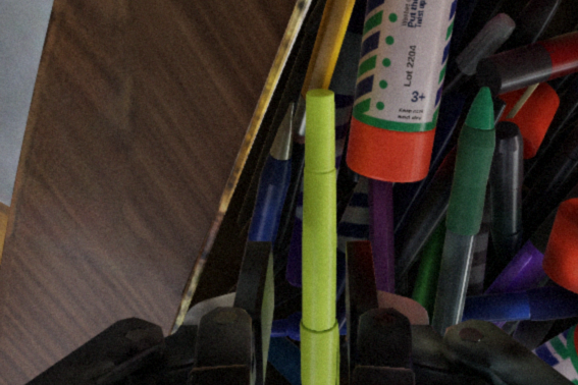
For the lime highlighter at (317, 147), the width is one centimetre.
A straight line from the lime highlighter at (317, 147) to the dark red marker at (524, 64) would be seven centimetres long.
